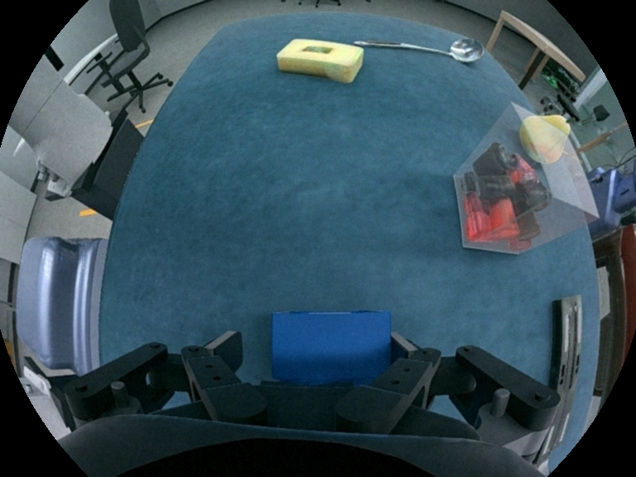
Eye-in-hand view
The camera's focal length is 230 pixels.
From the camera, how far is the silver ladle at 460,50? I need it in millimetres.
The silver ladle at 460,50 sits about 299 millimeters away.
what is distance of the surface at 371,171 to the camera
I need it in millimetres.
Roughly 211 millimeters.
How long would a straight line from the clear box at 516,195 to the silver ladle at 460,50 be? I need it in millimetres.
They're about 448 millimeters apart.
What's the depth of the yellow sponge at 295,56 in this frame? I need it in millimetres.
238 millimeters from the camera.
Looking at this photo, is the clear box at 516,195 or the surface at 455,374 farther from where the picture was taken?
The more distant is the clear box at 516,195.
Could you estimate how far the surface at 431,313 is from the camera? I need it in millimetres.
Its depth is about 169 millimeters.
